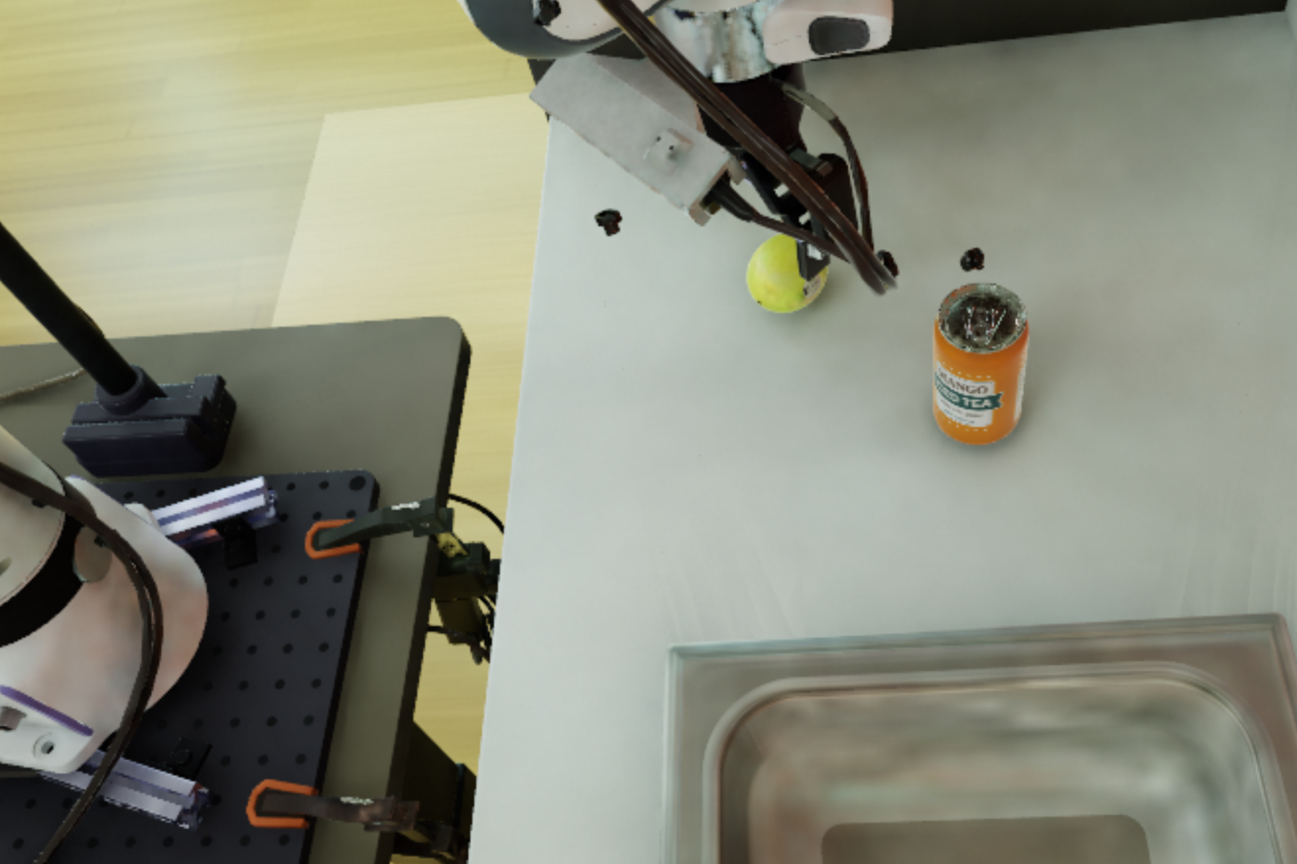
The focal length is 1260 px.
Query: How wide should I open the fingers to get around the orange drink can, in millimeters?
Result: 55 millimetres
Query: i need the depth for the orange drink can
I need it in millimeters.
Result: 778 millimetres
